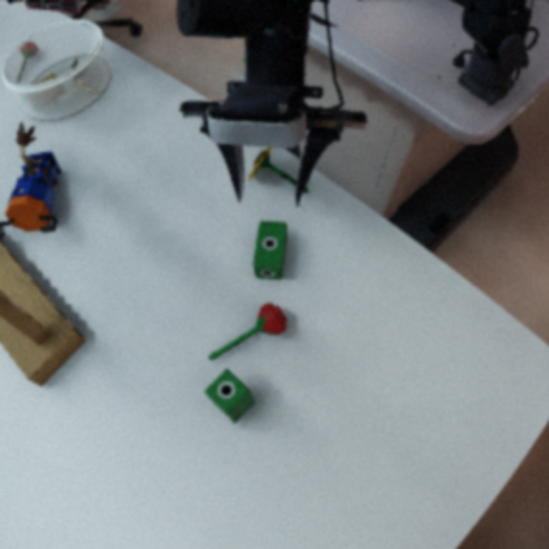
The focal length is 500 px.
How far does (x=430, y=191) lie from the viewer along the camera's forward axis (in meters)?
1.291

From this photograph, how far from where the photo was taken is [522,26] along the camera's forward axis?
49.1 cm

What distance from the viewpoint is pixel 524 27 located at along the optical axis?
49.5cm

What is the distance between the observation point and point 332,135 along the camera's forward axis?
1.414ft

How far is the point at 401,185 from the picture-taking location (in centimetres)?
110.1

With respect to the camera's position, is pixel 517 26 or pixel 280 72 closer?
pixel 280 72

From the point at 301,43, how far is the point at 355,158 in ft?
2.379

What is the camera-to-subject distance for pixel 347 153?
3.692ft

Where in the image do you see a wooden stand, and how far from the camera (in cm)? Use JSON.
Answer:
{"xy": [10, 291], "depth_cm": 49.4}

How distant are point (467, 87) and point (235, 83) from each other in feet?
1.131

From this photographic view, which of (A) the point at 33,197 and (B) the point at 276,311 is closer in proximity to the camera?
(B) the point at 276,311

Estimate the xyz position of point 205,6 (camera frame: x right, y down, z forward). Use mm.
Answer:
(-54, -211, 356)

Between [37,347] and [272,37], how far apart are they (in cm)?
36.8

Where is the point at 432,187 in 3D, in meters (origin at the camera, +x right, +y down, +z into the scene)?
(0.423, -0.234, 1.297)

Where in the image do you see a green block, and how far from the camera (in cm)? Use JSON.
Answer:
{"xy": [268, 241], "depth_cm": 50.7}

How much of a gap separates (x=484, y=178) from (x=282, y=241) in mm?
1015

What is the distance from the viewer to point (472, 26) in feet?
1.687

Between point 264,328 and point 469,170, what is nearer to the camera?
point 264,328

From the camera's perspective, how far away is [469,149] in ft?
4.441
